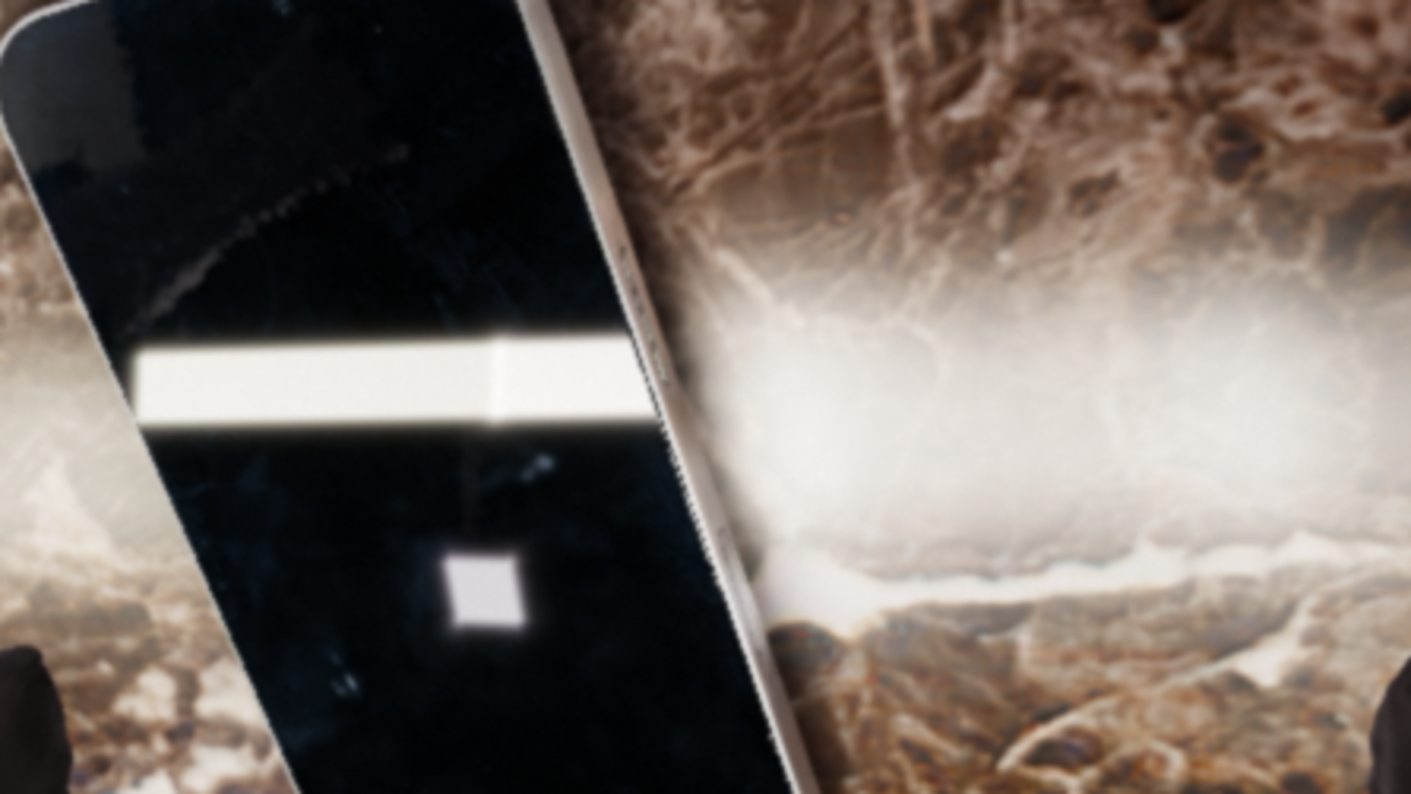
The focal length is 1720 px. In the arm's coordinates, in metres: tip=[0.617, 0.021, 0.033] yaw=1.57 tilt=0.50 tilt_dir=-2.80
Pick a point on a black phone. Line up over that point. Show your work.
Black phone: at (463, 472)
Going straight down, the gripper lands at: (858, 275)
Gap right in the image ~ -0.047 m
Gap up in the image ~ -0.025 m
Image right, in the arm's axes = (cos(yaw), sin(yaw)) = (cos(1.57), sin(1.57)) = (0.001, 1.000)
Image up, in the arm's axes = (-sin(yaw), cos(yaw)) = (-1.000, 0.001)
Move = gap right * image right + gap up * image up = -0.047 * (0.001, 1.000) + (-0.025) * (-1.000, 0.001) = (0.025, -0.047) m
Target = tip + move = (0.617, 0.021) + (0.025, -0.047) = (0.642, -0.026) m
Length of the move = sqrt(0.025**2 + (-0.047)**2) = 0.053 m
Lined up before moving (within 0.02 m)? 0.053 >= 0.02, so no
